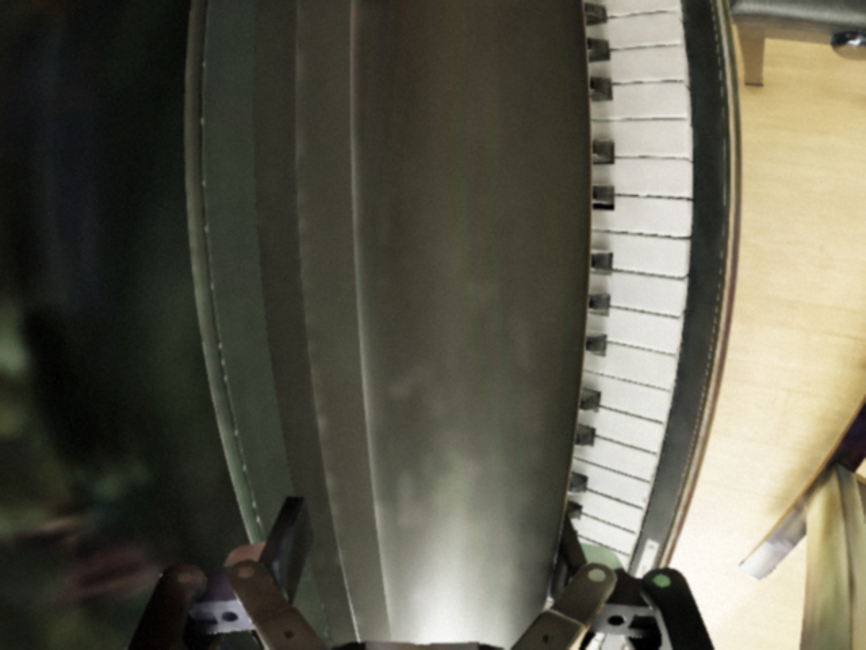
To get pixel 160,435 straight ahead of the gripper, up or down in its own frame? down
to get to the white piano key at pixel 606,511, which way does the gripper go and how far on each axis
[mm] right 134 mm, down 105 mm, forward 111 mm
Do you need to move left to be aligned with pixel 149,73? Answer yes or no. yes
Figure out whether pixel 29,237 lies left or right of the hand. left
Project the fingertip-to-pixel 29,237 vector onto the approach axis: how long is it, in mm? 75 mm
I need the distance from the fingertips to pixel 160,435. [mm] 257 mm
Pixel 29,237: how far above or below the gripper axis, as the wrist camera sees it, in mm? up 111 mm
